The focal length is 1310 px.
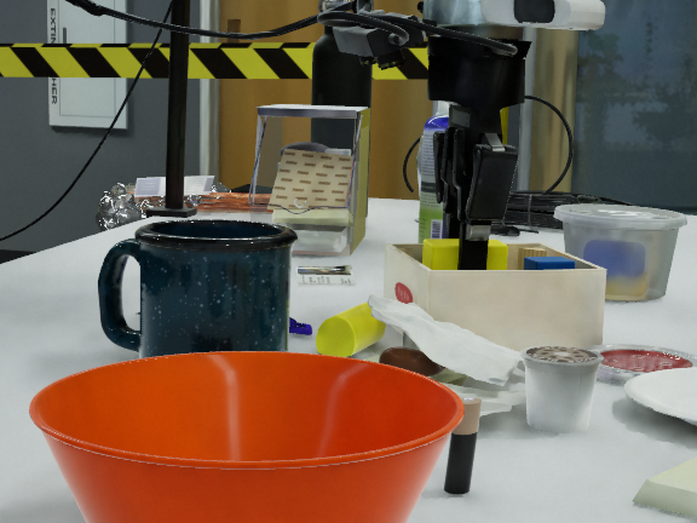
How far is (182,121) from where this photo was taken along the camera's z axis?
1633 millimetres

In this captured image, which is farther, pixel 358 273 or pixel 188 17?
pixel 188 17

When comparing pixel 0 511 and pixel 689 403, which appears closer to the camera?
pixel 0 511

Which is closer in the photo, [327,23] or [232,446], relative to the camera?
[232,446]

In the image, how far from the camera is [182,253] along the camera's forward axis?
0.80m

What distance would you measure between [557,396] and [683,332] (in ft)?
1.08

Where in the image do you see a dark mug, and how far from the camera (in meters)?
[247, 280], 0.805 meters

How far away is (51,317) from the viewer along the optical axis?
1.01 m

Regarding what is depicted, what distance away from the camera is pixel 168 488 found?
46.4cm

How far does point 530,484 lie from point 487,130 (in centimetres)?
36.2

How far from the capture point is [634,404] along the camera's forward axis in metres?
0.81

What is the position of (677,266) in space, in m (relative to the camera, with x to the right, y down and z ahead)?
(0.341, 0.006, 1.361)

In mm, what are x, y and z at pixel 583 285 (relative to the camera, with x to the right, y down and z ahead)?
(167, 17, 932)

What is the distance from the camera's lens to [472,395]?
780 mm

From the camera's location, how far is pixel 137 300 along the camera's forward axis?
3.580ft

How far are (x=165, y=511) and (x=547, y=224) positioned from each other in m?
1.20

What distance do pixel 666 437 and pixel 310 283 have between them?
0.51 meters

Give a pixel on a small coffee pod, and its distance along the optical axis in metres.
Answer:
(551, 408), 0.736 metres

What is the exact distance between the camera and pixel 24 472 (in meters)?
0.65
